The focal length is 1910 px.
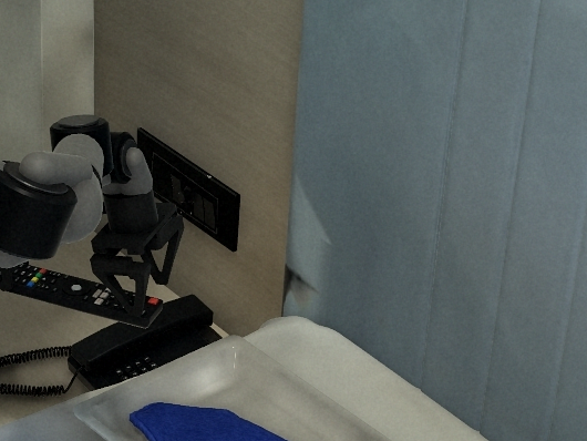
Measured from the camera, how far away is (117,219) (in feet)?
7.085

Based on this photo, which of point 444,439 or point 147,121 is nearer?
point 444,439

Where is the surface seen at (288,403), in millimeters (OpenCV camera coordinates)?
(-6, 209, 2181)

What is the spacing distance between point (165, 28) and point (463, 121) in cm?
63.9

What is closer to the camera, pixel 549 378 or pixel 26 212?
pixel 26 212

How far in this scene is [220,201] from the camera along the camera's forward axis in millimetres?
2565

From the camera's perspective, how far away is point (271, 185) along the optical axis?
2474 mm

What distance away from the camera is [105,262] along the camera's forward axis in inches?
84.83

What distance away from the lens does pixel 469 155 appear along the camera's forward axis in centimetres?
206.1

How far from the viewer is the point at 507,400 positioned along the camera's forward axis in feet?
6.984

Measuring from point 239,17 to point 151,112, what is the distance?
0.930 feet

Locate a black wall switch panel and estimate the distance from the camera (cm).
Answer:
[228,229], 257.0 cm

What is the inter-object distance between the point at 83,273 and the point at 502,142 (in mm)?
934

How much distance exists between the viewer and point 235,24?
243.5 centimetres

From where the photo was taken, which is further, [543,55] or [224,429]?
[224,429]

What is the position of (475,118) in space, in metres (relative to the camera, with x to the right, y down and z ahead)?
(0.194, -0.109, 2.035)

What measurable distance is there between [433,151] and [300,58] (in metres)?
0.244

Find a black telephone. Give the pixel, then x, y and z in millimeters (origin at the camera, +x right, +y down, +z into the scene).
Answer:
[104, 350], at (-248, 171, 2513)

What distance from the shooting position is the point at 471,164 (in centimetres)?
206.2
